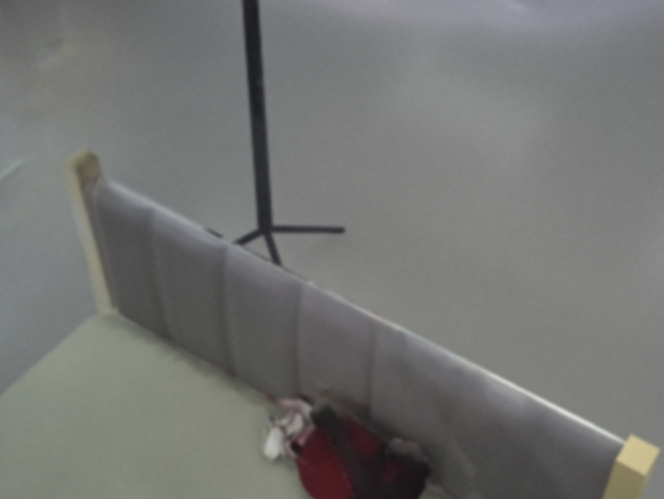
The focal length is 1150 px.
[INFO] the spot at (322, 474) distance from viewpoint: 2.06 metres.
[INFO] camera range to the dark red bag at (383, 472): 2.02 metres.
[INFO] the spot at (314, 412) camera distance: 2.05 metres.
